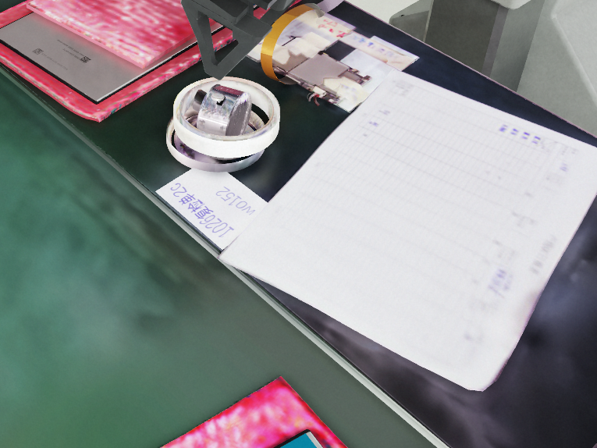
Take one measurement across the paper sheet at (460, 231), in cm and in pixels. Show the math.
True size ≈ 21.0 cm
Endpoints: (313, 153), (549, 278)
Size in the image = sqrt((549 - 313)^2 + (278 - 153)^2) = 267 px
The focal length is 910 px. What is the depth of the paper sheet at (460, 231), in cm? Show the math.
Distance = focal length * true size / size in the image = 910 * 21.0 / 267 = 71.6 cm
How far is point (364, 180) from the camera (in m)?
0.744
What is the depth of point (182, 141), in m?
0.781
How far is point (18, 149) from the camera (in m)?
0.784
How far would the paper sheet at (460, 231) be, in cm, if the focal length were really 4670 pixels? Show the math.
Distance = focal length * true size / size in the image = 4670 * 21.0 / 267 = 367.3 cm
